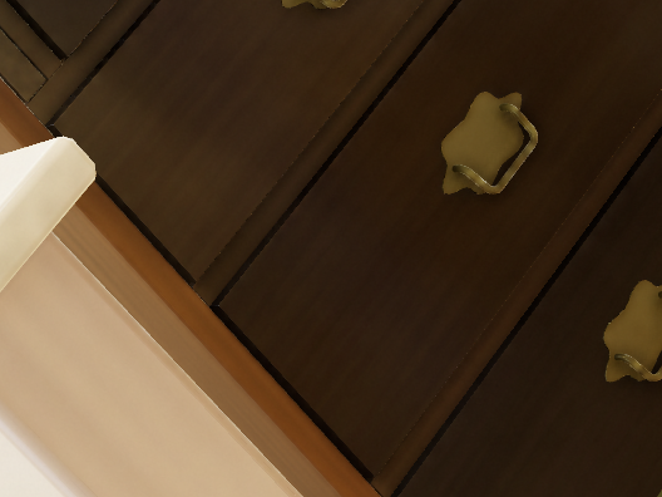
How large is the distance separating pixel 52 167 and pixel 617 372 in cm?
138.1

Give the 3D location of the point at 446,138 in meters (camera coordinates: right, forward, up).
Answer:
(0.071, 1.965, 0.067)

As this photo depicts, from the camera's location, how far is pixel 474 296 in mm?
1963

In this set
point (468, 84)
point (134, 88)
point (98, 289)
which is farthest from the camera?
point (468, 84)

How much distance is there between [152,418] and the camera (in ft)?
2.24

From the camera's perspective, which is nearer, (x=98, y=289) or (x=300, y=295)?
(x=98, y=289)

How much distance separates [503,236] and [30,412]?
1.33 meters

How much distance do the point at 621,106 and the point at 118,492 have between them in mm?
1398

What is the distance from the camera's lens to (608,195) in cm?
203.9

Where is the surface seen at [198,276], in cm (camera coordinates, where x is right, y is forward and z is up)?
(-7.6, 185.4, -1.6)

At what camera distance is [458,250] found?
196.0 centimetres

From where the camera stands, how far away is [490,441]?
195.6 cm

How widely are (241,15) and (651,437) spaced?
386mm

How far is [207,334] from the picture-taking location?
185.7 cm

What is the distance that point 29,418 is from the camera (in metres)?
0.67

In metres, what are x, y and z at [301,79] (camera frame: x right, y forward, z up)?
(-0.018, 1.912, 0.101)

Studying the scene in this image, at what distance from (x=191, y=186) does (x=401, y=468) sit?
21.8 cm

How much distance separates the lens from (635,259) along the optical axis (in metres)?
2.04

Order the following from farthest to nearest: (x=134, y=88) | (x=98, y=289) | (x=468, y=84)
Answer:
(x=468, y=84)
(x=134, y=88)
(x=98, y=289)

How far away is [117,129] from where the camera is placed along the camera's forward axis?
1.84 meters

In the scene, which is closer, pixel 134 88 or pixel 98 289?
pixel 98 289

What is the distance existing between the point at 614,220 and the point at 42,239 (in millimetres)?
1396
